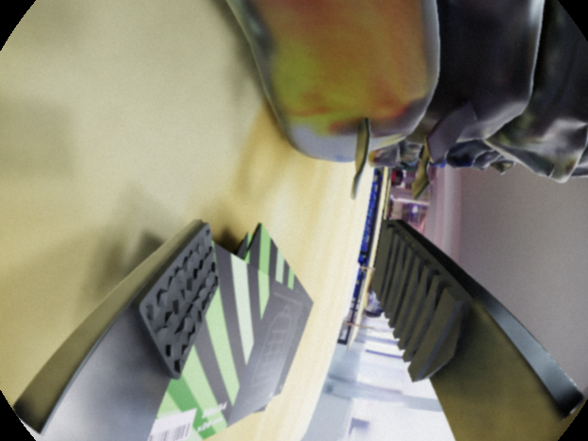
> distance from camera to the point at (445, 386) (cm)? A rough figure will do. Tell me briefly.
The point at (445, 386) sits about 3 centimetres away.
> Which object has the greater depth, the point at (146, 165) or the point at (80, 221)? Tell me briefly.
Farther: the point at (146, 165)
> Camera-to-point at (408, 80) range (cm)? A rough figure will do. Tell me briefly.
Estimated at 10 centimetres.
> What's the depth to the point at (143, 175) (cm)? A rough figure will do. Tell me briefly.
Estimated at 9 centimetres.
> How far back from the lens is the point at (433, 80) (cm)? A rough figure will do. Tell me briefly.
Around 11 centimetres.
> What's the camera depth reading for the point at (147, 224) (cm)? A rough figure will do. Tell me briefly.
It's about 10 centimetres away.
